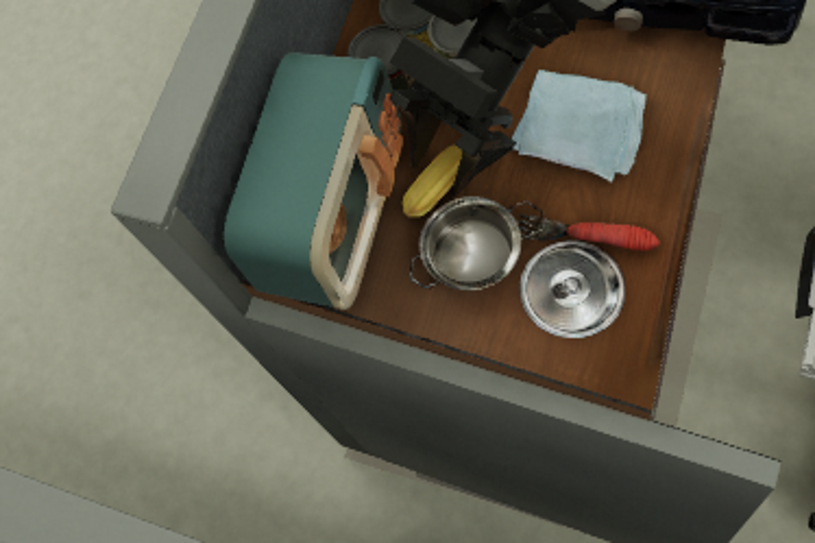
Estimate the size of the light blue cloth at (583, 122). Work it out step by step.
Real size: about 11.4 cm
Edge pixels: (527, 106), (640, 139)
Size in pixels = sqrt((640 - 527)^2 + (139 - 106)^2) = 118 px
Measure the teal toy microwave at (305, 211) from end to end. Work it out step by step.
Real size: about 23.5 cm
Edge pixels: (278, 296), (355, 59)
Size in pixels = sqrt((355 - 278)^2 + (296 - 59)^2) = 249 px
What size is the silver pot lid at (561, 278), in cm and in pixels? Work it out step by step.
Real size: about 9.4 cm
Edge pixels: (536, 253), (607, 324)
Size in pixels = sqrt((607 - 536)^2 + (324 - 253)^2) = 100 px
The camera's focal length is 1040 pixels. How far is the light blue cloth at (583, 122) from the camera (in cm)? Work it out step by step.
Depth = focal length * real size / size in pixels = 1040 * 11.4 / 118 = 100.5 cm
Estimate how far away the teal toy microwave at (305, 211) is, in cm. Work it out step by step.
Depth = focal length * real size / size in pixels = 1040 * 23.5 / 249 = 98.2 cm
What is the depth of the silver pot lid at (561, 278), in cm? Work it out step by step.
Depth = focal length * real size / size in pixels = 1040 * 9.4 / 100 = 97.8 cm
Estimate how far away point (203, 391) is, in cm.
180.4
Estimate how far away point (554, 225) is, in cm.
100.1
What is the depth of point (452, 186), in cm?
105.1
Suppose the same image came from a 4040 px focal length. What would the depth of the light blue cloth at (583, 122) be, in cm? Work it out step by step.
Depth = focal length * real size / size in pixels = 4040 * 11.4 / 118 = 390.3 cm
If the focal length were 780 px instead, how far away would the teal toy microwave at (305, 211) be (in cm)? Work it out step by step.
Depth = focal length * real size / size in pixels = 780 * 23.5 / 249 = 73.6 cm
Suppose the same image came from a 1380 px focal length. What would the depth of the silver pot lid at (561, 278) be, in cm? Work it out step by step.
Depth = focal length * real size / size in pixels = 1380 * 9.4 / 100 = 129.7 cm
